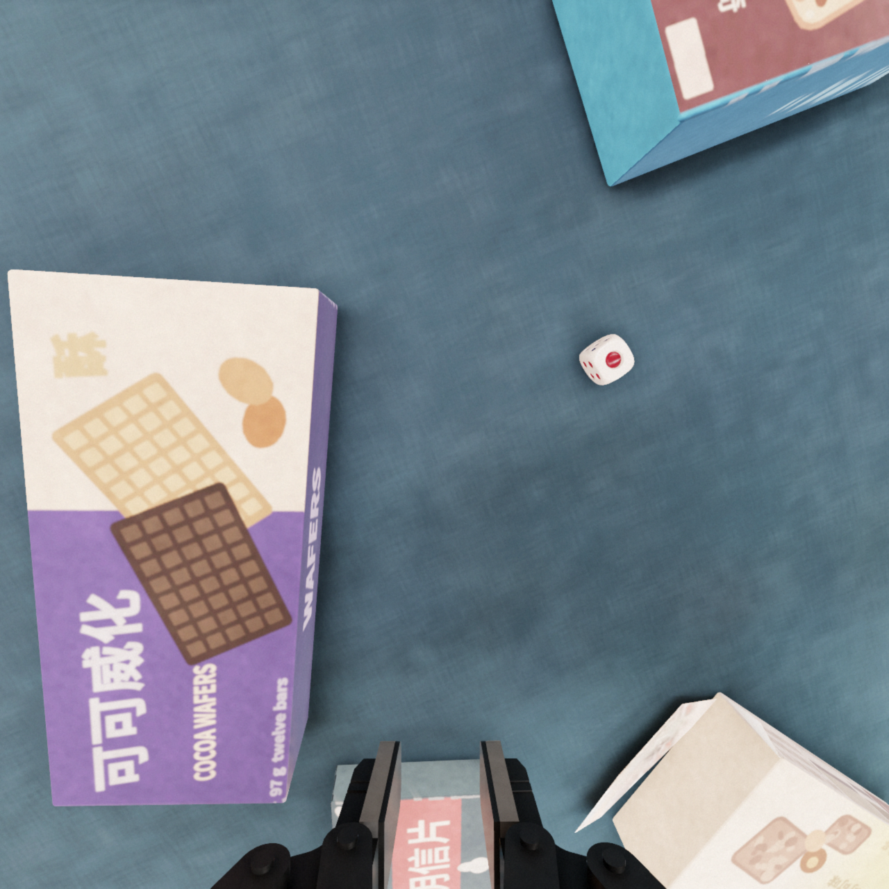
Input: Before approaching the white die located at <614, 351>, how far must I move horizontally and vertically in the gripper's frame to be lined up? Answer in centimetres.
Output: You'd move 7.8 cm right and 15.4 cm up.
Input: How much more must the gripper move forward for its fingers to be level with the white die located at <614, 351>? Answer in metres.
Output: Roughly 0.050 m ahead of the tips.
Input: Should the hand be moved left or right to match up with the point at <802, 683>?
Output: Right, as far as I can tell.
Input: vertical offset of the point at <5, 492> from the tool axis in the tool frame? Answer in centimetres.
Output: Move 9.1 cm up.
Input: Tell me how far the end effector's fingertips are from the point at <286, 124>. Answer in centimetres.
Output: Around 25.7 cm, I'd say.
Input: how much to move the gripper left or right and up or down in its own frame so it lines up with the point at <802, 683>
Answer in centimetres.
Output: It's 21.3 cm right and 2.6 cm down in the gripper's frame.
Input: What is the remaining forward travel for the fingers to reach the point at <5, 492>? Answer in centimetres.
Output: 5.6 cm in the pointing direction.
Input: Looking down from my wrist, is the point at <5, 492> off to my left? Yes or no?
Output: yes
